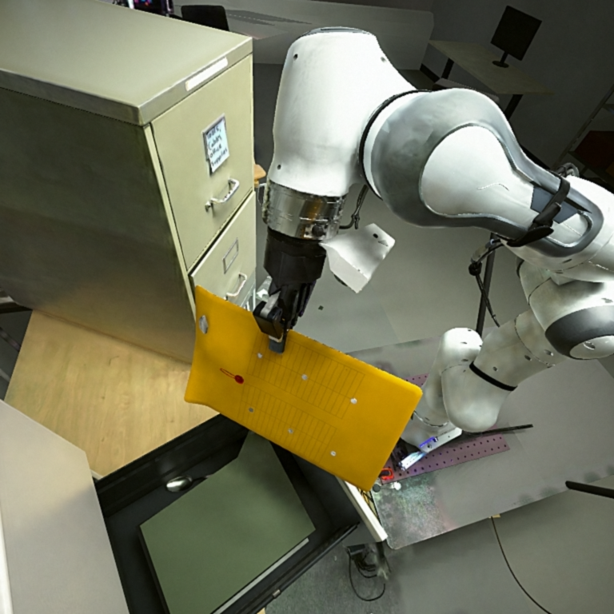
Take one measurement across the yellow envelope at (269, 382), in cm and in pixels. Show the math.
Actual span ≈ 34.8 cm
Edges: (194, 348), (397, 441)
Span in the image = √((397 − 194)² + (441 − 348)²) = 223 px
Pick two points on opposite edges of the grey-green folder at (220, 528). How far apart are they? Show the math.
Actual span ≈ 21.3 cm
Edges: (190, 490), (258, 575)
Span in the image = √((258 − 190)² + (575 − 490)²) = 109 px
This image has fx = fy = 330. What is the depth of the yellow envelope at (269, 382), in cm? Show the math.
Distance from the camera = focal length × actual span ÷ span in the image = 330 × 34.8 ÷ 223 = 51.5 cm
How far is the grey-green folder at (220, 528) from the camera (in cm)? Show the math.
Distance from the camera = focal length × actual span ÷ span in the image = 330 × 21.3 ÷ 109 = 64.5 cm
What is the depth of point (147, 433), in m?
0.911
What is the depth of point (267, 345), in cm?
47.9
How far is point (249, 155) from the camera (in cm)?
83.4
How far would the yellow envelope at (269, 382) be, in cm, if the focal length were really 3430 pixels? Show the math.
Distance from the camera = focal length × actual span ÷ span in the image = 3430 × 34.8 ÷ 223 = 535.3 cm
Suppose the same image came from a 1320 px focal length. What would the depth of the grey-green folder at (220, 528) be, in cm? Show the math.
Distance from the camera = focal length × actual span ÷ span in the image = 1320 × 21.3 ÷ 109 = 257.9 cm
